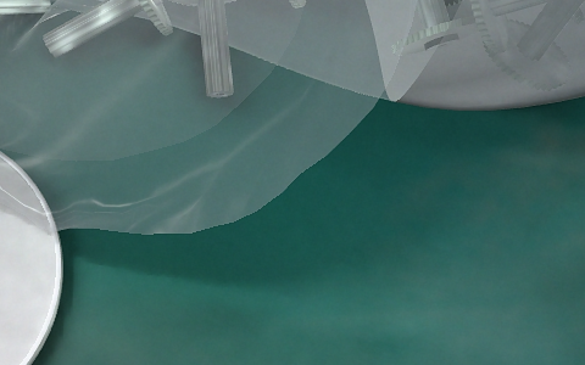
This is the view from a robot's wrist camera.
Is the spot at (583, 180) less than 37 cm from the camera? Yes.
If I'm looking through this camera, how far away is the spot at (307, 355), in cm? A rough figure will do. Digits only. 17
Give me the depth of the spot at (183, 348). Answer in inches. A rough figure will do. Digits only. 7
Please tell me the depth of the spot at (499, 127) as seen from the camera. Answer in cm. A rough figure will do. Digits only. 19
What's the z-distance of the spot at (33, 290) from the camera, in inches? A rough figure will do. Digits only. 7
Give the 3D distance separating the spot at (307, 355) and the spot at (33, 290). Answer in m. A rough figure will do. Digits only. 0.06
